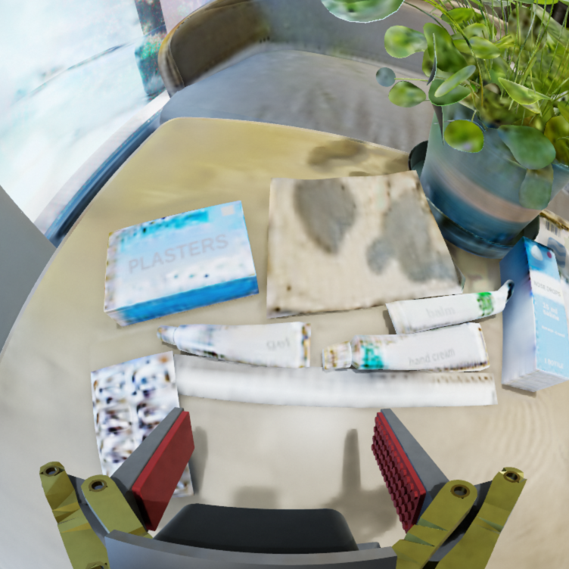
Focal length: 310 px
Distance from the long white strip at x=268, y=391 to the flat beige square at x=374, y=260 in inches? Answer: It comes to 4.7 in.
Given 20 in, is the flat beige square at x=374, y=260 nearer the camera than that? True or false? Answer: True.
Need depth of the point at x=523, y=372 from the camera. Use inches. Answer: Approximately 6.2 in.
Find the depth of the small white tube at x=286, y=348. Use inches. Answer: The small white tube at x=286, y=348 sits about 7.6 in away.
